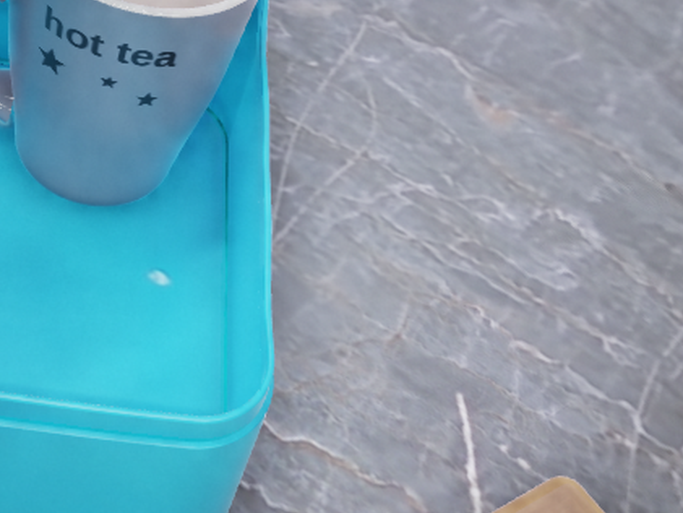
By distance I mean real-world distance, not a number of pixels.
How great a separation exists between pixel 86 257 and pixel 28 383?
50 mm

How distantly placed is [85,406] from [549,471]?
0.529ft

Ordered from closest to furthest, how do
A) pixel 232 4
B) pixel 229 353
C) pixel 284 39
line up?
1. pixel 232 4
2. pixel 229 353
3. pixel 284 39

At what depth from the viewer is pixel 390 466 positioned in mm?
435

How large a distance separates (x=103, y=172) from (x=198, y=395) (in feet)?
0.235

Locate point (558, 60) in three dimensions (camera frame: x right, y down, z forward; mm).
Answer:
(83, -74, 584)

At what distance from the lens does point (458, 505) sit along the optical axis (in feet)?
1.419

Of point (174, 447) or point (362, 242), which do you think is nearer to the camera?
point (174, 447)

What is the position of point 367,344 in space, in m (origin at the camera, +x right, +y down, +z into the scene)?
(0.008, 0.027, 0.462)

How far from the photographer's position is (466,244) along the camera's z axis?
503mm

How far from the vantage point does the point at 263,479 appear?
1.376ft

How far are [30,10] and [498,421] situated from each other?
0.590ft

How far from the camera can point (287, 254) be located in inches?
18.79

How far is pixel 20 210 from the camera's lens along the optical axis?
0.454 meters

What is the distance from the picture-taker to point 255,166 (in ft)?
1.452

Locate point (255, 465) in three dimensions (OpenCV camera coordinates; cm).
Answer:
(-2.4, 5.7, 42.2)

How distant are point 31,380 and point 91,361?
0.018 meters

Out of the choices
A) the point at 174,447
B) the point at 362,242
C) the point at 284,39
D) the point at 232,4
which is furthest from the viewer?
the point at 284,39

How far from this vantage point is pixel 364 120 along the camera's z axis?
20.82 inches

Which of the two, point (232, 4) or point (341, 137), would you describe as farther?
point (341, 137)

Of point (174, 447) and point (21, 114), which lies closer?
point (174, 447)

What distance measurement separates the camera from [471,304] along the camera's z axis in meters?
0.486

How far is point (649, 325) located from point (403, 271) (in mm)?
85
